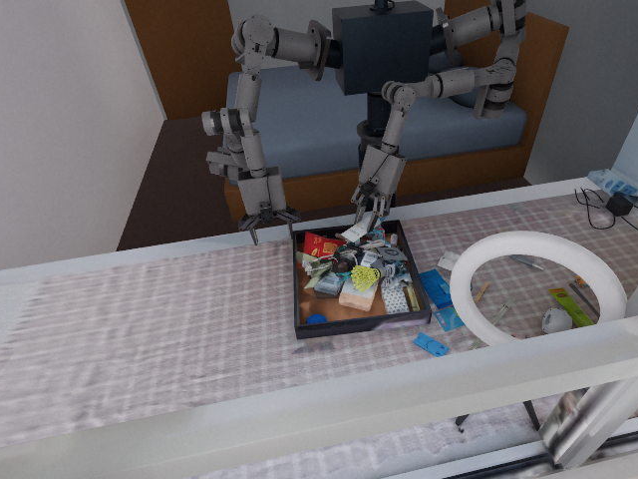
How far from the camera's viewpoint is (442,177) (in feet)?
8.22

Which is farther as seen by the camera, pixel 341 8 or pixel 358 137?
pixel 358 137

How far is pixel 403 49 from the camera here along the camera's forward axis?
114.8cm

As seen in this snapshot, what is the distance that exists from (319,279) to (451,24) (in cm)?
88.0

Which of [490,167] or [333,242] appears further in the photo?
[490,167]

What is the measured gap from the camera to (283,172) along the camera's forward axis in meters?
2.35

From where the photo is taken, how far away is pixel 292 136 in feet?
7.63

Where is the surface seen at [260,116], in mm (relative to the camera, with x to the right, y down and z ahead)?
(-387, -819, 2582)

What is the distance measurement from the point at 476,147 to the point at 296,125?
116.3 cm

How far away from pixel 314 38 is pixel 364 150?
0.42 m

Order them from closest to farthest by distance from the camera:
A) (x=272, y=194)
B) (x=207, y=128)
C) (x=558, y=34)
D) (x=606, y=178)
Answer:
1. (x=207, y=128)
2. (x=272, y=194)
3. (x=606, y=178)
4. (x=558, y=34)

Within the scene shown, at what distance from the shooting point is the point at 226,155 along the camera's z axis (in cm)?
103.2

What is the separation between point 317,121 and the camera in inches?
96.77

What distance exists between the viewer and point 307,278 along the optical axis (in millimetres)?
1073

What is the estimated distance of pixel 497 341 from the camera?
60.8 centimetres

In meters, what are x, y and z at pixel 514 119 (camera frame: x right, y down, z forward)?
(1.231, -0.754, 2.345)

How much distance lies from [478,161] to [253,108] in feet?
6.20
